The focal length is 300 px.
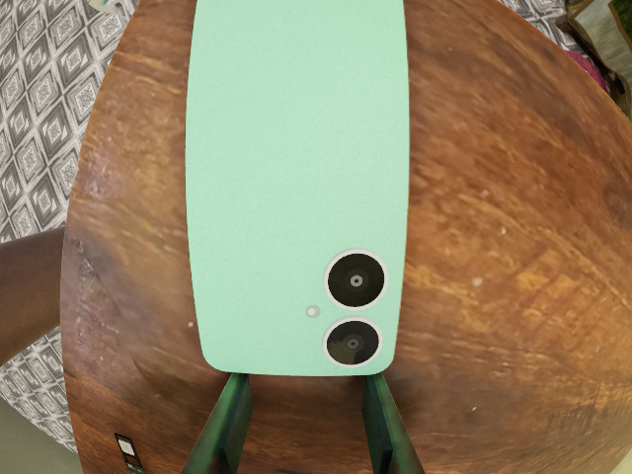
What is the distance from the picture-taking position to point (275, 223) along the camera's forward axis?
101 mm

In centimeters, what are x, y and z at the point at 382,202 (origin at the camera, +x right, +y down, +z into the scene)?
(2.2, -1.1, 10.0)

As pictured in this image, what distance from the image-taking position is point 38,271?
328 millimetres

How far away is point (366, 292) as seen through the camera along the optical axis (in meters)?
0.105

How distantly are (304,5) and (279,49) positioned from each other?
0.067ft

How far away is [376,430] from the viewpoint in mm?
86

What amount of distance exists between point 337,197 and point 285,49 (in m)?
0.054

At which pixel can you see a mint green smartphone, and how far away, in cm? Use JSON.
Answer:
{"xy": [332, 232], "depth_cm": 10.2}

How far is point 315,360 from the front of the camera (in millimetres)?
112

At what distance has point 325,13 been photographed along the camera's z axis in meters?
0.086

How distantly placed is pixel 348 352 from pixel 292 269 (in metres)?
0.039

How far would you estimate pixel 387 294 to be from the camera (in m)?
0.106

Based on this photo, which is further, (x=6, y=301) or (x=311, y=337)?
(x=6, y=301)

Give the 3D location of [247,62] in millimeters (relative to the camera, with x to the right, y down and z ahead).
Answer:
(-23, -59, 90)

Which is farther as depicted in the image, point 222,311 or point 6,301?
point 6,301

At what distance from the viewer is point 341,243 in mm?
103

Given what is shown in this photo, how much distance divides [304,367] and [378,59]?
11.7cm
